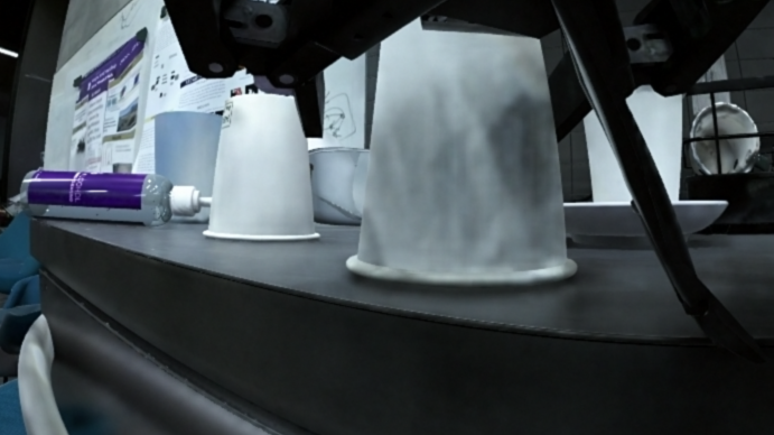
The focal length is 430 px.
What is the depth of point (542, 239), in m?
0.112
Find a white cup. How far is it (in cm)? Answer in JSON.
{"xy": [501, 220], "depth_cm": 11.0}
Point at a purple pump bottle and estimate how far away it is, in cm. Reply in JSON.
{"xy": [138, 195], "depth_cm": 34.2}
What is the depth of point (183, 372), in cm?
13.8
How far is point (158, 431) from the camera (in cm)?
14.6
